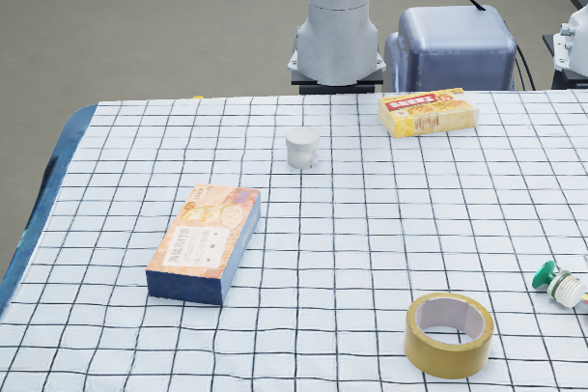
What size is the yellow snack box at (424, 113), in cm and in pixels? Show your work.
Real size ≈ 16.2 cm
Opposite edges: (379, 119), (478, 106)
Apparent size = √((478 - 379)² + (119 - 106)²) = 100 px
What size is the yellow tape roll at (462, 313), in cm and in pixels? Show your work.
Real size ≈ 9.5 cm
Opposite edges: (404, 327), (491, 344)
Apparent size = √((491 - 404)² + (344 - 327)²) = 89 px
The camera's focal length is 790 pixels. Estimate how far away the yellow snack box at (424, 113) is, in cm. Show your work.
Distance = focal length × real size / apparent size = 790 × 16.2 / 100 = 128.0 cm
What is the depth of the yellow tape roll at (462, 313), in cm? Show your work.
Distance = focal length × real size / apparent size = 790 × 9.5 / 89 = 84.3 cm
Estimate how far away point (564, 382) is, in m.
0.87
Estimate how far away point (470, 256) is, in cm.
105.1
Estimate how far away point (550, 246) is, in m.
1.06
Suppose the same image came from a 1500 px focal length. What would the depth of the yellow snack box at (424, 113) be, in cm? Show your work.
Distance = focal length × real size / apparent size = 1500 × 16.2 / 100 = 243.0 cm
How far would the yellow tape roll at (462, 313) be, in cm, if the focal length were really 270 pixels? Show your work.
Distance = focal length × real size / apparent size = 270 × 9.5 / 89 = 28.8 cm
